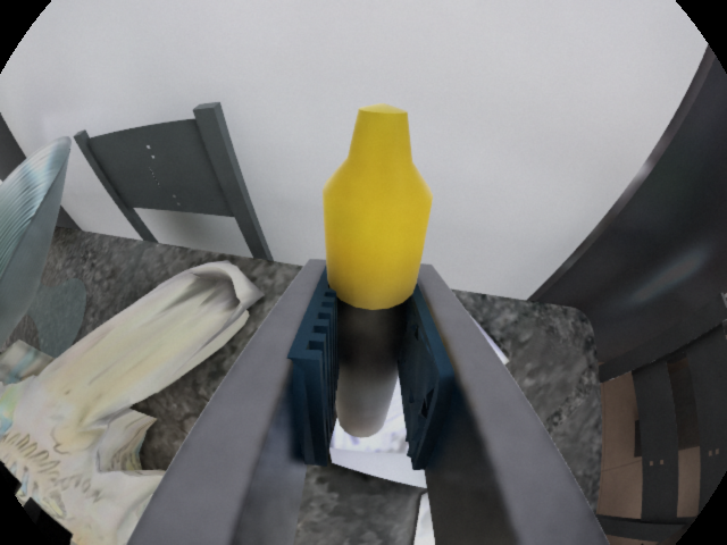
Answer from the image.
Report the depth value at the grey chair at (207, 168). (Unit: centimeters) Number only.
37.7

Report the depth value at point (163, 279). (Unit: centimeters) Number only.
30.8

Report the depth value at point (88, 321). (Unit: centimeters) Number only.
26.6

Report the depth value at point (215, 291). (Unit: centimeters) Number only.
28.8

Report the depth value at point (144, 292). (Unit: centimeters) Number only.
29.7

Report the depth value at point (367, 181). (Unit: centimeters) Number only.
3.8

